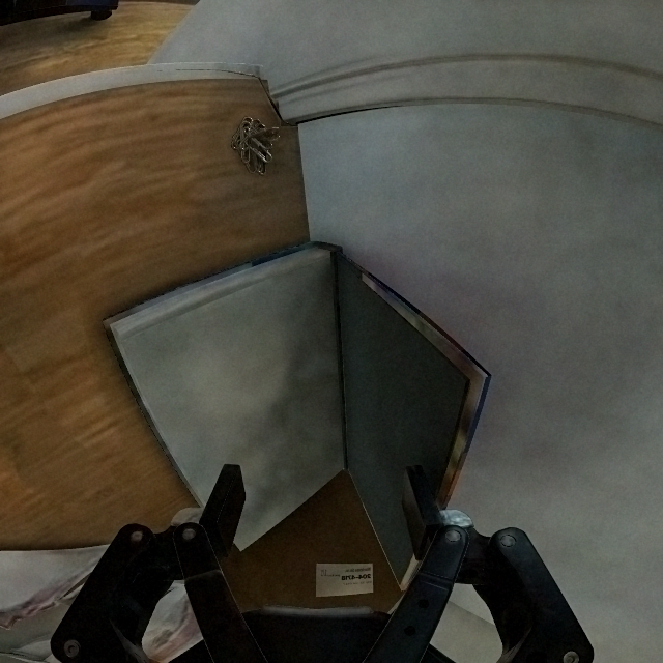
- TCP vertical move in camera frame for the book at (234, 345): Up
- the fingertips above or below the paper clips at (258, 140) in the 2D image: Below
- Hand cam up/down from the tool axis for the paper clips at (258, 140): Up
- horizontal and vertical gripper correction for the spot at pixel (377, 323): Right: 2.7 cm and up: 5.9 cm
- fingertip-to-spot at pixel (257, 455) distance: 9.9 cm
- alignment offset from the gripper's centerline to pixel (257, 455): Left: 5.0 cm and down: 4.7 cm
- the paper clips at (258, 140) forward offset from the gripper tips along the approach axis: 8.1 cm
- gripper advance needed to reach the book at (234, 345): 5.4 cm
